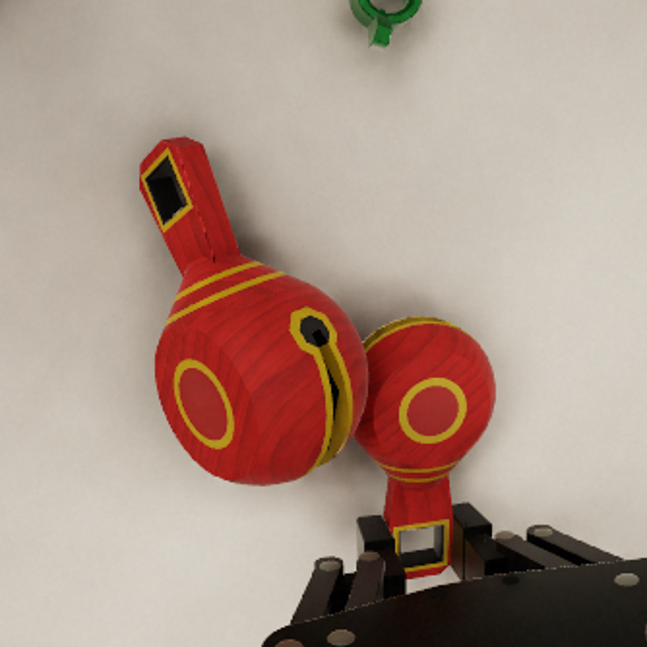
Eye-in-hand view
Prompt: is the surface at x=221, y=388 nearer to camera compared to the surface at x=154, y=400
Reply YES or NO.
Response: YES

Prompt: is the surface at x=248, y=442 nearer to camera compared to the surface at x=353, y=549
Reply YES or NO.
Response: YES

Prompt: is the surface at x=436, y=276 nearer to camera compared to the wing nut at x=367, y=14
Reply YES or NO.
Response: NO

